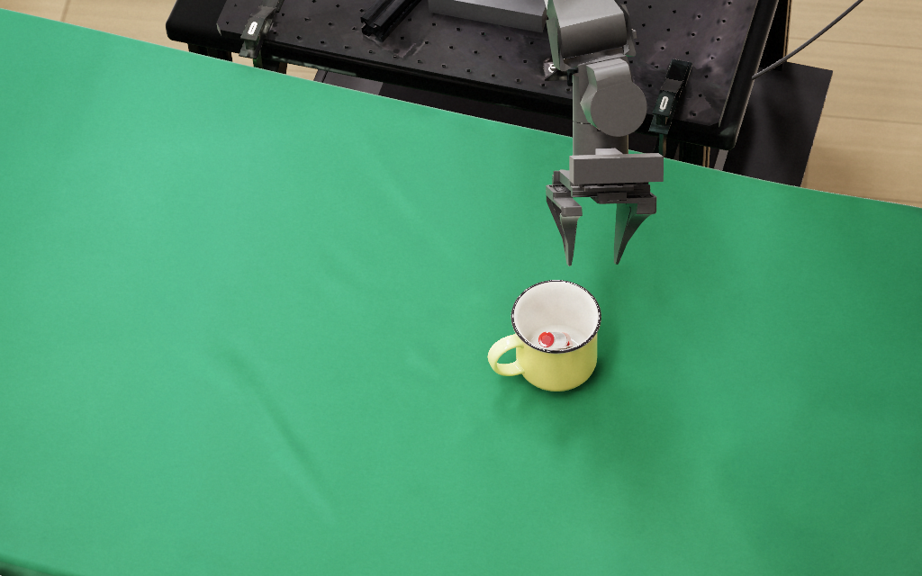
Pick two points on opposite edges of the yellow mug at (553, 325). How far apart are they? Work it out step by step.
True size ≈ 11.8 cm
Opposite edges: (533, 385), (569, 281)
Size in pixels = √((569 - 533)² + (385 - 281)²) = 110 px
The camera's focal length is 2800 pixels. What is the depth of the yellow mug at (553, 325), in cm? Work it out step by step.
Distance from the camera = focal length · true size / size in pixels = 2800 · 11.8 / 110 = 300.4 cm
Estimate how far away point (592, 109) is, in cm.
275.6
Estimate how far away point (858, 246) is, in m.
3.116
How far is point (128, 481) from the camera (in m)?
2.968
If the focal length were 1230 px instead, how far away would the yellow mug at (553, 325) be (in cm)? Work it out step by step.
Distance from the camera = focal length · true size / size in pixels = 1230 · 11.8 / 110 = 131.9 cm
